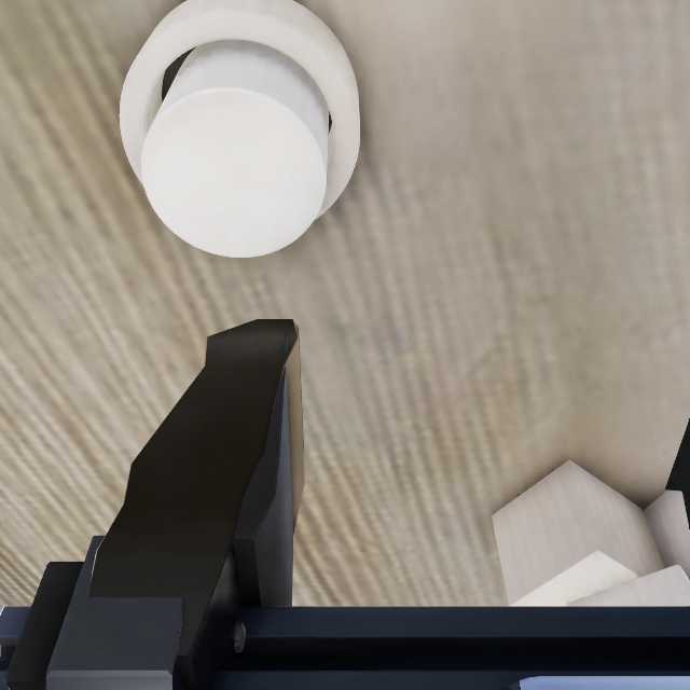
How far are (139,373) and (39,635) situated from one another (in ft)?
0.407

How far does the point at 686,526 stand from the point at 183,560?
0.171m

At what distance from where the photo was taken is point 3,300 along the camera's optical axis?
0.172 meters

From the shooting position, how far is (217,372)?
0.083 m

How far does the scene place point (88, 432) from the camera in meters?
0.197

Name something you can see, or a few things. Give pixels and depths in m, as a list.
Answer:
- wooden cube (549, 526): 0.195 m

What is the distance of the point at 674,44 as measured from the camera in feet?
0.457

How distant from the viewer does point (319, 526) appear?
0.219m

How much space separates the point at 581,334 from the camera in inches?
7.02

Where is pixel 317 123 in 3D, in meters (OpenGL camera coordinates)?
(-0.004, 0.035, -0.123)

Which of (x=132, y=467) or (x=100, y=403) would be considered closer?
(x=132, y=467)

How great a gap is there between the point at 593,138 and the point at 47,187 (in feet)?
0.352

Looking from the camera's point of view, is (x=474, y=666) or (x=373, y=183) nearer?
(x=474, y=666)

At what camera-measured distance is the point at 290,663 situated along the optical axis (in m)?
0.068

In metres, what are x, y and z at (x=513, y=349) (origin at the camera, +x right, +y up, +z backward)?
(0.039, -0.001, -0.181)

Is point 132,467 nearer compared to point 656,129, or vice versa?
point 132,467

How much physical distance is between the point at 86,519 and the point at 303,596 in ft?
0.227

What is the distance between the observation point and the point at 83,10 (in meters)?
0.135
